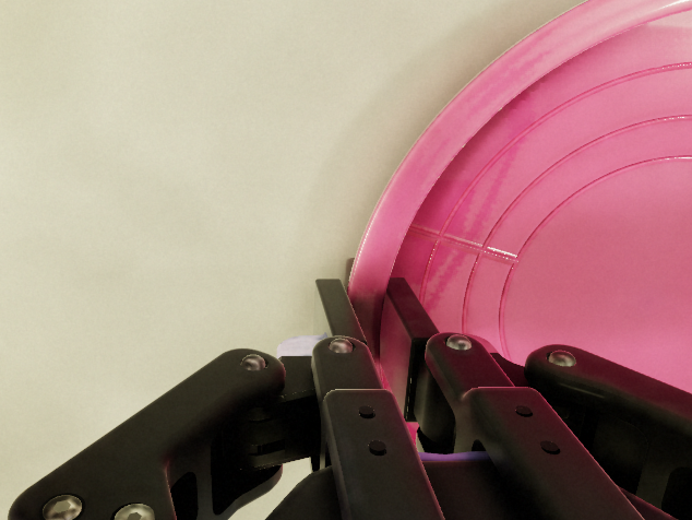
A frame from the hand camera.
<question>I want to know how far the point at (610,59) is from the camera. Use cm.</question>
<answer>About 16.8 centimetres.</answer>
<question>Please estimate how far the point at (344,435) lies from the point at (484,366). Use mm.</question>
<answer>About 41 millimetres.</answer>
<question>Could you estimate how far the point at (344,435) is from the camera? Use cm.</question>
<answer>About 9.3 centimetres.</answer>
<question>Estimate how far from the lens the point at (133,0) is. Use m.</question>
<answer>About 0.151 metres.</answer>
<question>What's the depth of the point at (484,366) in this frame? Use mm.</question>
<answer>About 124 millimetres.</answer>
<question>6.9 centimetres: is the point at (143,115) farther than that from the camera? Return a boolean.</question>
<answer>True</answer>
